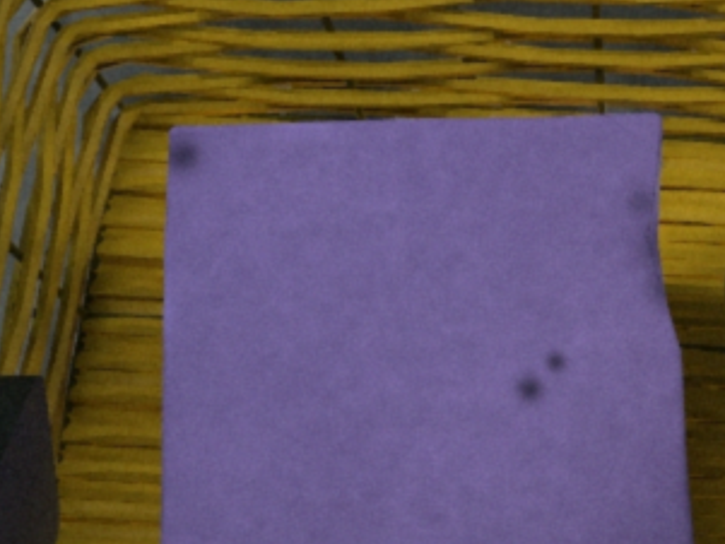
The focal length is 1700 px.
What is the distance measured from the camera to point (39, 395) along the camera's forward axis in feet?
0.614

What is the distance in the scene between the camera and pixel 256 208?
0.196 meters

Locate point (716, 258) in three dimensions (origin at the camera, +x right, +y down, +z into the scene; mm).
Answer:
(53, -2, 253)

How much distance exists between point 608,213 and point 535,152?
1.1cm

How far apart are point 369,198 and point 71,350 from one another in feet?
0.243

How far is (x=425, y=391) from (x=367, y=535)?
0.056 feet

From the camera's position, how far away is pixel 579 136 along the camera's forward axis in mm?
197

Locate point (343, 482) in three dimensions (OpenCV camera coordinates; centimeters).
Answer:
(-0.2, 2.3, 18.6)

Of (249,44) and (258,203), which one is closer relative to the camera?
(258,203)

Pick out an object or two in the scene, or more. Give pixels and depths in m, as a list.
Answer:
- purple block (456, 393): 0.188 m

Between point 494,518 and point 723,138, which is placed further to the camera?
point 723,138

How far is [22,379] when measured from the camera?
7.29 inches

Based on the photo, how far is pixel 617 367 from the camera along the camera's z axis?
0.188 meters

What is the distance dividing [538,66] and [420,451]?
0.284 feet

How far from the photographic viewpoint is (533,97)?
255mm

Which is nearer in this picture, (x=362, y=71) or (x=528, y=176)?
(x=528, y=176)

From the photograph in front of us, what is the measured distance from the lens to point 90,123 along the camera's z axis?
256 millimetres

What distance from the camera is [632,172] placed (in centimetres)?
19.6
